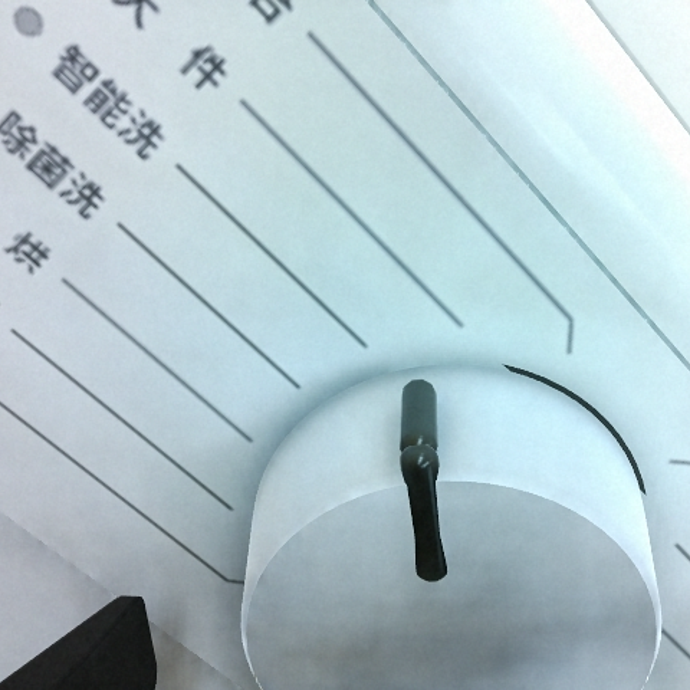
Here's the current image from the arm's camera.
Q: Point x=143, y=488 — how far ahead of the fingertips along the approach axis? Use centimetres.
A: It's 1.7cm.
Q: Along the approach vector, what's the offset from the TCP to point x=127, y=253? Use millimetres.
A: Around 17mm forward.
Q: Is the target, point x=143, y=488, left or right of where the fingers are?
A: Pretty sure it's left.
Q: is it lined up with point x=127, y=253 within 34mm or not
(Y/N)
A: N
